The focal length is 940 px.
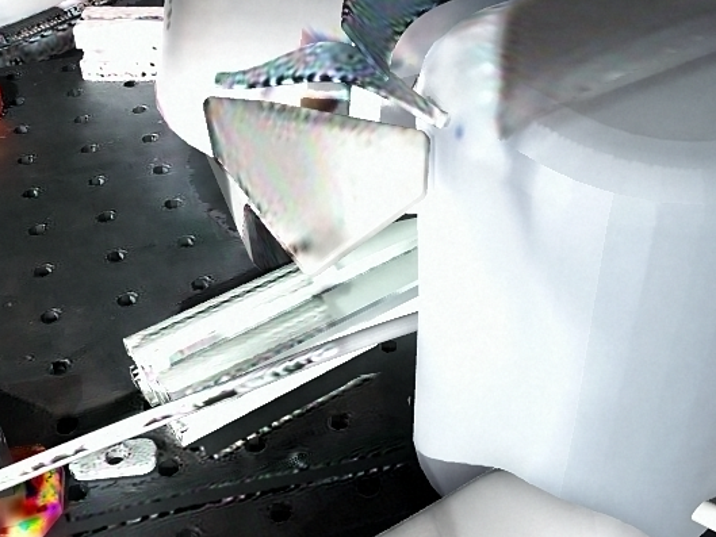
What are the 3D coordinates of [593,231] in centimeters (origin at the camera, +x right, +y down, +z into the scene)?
(4.3, -0.7, 17.3)

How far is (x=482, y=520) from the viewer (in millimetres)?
215

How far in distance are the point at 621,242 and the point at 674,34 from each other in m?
0.059

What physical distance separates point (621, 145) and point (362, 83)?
50mm

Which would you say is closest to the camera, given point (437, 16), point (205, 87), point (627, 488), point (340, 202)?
point (340, 202)

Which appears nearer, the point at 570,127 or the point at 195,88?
the point at 570,127

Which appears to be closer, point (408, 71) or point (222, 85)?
point (222, 85)

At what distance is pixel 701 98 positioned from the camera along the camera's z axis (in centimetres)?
18.3

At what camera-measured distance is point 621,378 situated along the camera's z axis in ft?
0.628

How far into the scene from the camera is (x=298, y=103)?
30.3 cm

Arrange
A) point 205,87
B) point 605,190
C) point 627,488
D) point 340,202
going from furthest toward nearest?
point 205,87 → point 627,488 → point 340,202 → point 605,190

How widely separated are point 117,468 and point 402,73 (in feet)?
0.482

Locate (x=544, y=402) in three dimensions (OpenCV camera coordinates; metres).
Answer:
(0.041, 0.029, 0.205)

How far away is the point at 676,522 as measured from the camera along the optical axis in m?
0.227

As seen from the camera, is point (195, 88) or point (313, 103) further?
point (195, 88)

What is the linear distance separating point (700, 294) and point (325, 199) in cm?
7.5

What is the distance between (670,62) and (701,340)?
57 mm

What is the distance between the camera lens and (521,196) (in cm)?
18.0

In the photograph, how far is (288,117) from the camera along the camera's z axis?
201mm

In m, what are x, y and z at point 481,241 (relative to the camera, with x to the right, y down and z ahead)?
(0.026, -0.006, 0.196)

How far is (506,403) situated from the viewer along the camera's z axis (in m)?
0.214

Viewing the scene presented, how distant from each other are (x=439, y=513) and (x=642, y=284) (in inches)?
2.99

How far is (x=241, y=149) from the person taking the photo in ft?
0.670
